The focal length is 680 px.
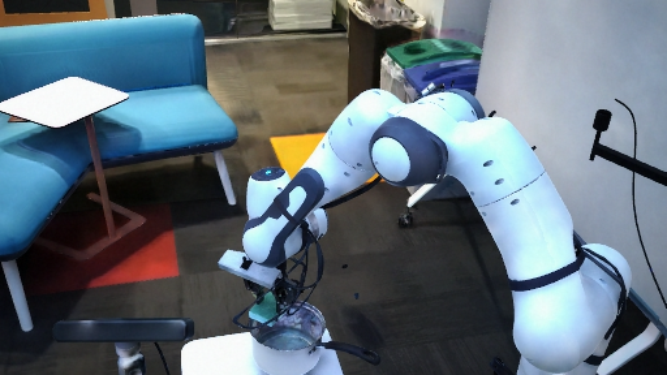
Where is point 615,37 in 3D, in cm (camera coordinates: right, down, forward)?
(87.9, -46.9, 212.8)

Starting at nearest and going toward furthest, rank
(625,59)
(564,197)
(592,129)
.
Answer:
1. (625,59)
2. (592,129)
3. (564,197)

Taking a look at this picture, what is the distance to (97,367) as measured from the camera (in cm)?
238.3

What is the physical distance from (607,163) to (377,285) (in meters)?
1.07

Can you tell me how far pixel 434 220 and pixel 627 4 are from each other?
4.907ft

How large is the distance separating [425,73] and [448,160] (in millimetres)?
2319

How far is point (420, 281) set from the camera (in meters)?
2.89

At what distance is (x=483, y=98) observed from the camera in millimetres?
3045

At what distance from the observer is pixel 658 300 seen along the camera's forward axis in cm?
201.4

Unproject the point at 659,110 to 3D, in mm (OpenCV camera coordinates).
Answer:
(935, -222, 1957)

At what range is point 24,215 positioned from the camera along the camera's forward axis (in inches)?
94.98

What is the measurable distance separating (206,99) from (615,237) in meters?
2.00

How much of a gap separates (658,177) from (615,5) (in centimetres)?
93.5

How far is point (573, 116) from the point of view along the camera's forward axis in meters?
2.38

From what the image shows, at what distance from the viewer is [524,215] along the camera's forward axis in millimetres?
934

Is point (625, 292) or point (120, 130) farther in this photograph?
point (120, 130)

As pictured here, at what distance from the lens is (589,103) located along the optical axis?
2282mm

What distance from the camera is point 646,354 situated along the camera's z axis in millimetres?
2567

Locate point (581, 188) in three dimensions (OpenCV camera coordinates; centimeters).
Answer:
(85.7, 0.2, 235.8)

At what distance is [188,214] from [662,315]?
2.10m

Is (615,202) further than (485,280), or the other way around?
(485,280)

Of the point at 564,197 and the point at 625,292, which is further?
the point at 564,197

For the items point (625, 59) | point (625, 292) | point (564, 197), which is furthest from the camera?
point (564, 197)
